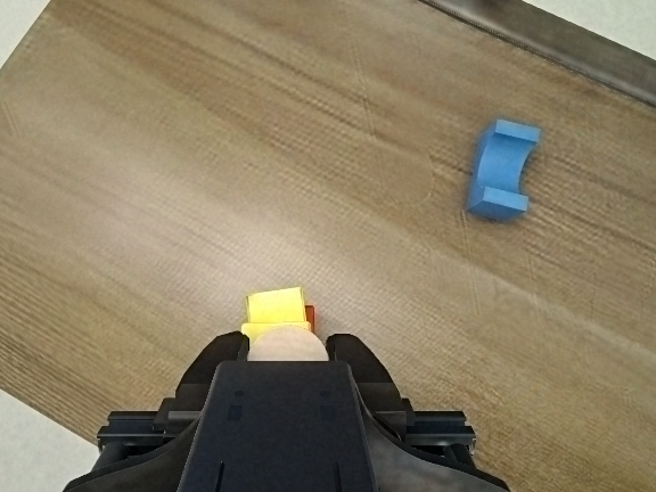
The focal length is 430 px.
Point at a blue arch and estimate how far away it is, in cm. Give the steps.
Position in the image: (493, 175)
Opposite edges: (494, 218), (512, 123)
Apparent span = √((512 − 494)² + (218 − 123)²) = 97 px
True span ≈ 6.6 cm
Depth = focal length × true span / apparent span = 430 × 6.6 / 97 = 29.3 cm
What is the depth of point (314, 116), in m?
0.329
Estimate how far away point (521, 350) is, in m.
0.298
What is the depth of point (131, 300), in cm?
30.5
